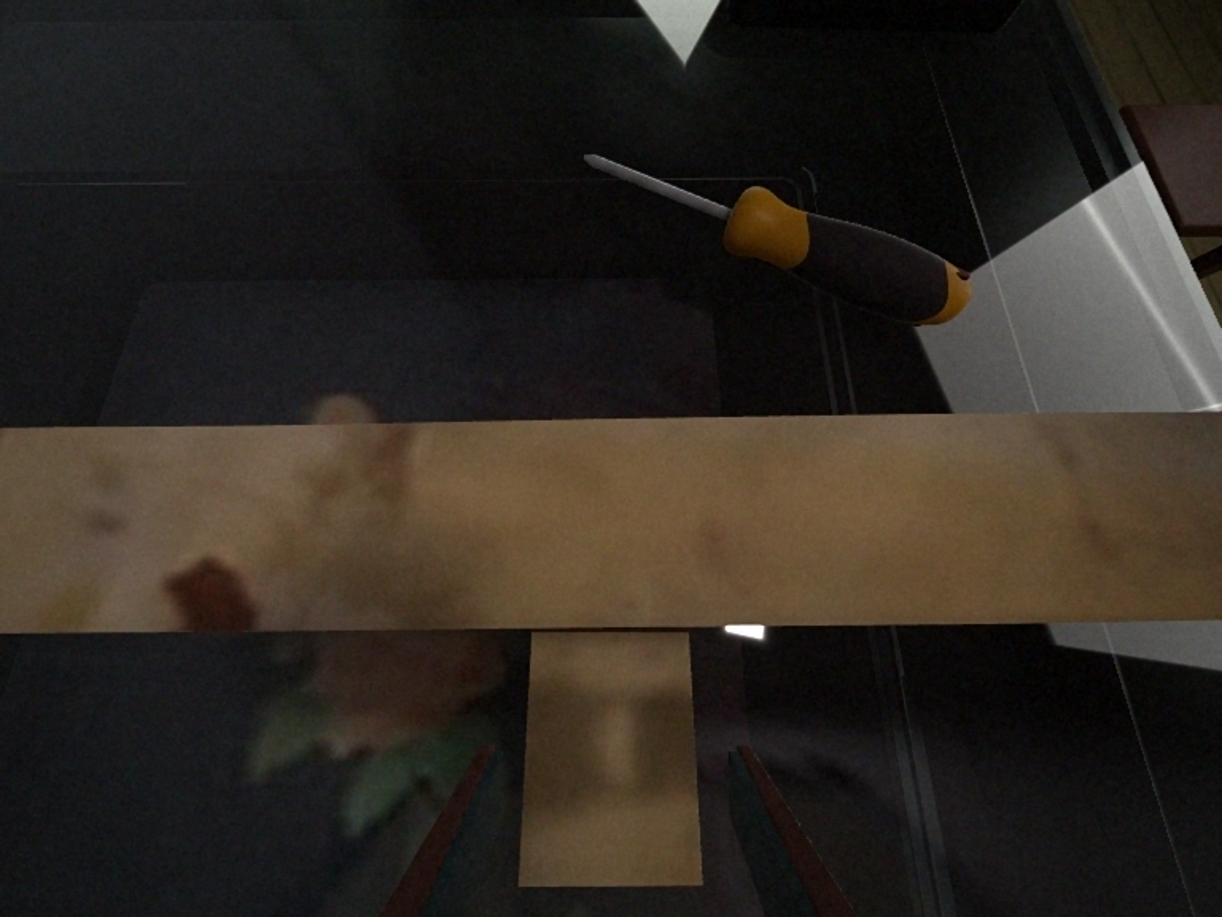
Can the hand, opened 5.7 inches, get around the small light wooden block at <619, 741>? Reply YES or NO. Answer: YES
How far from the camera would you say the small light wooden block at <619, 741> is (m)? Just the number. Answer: 0.129
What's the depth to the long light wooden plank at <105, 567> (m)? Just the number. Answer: 0.134
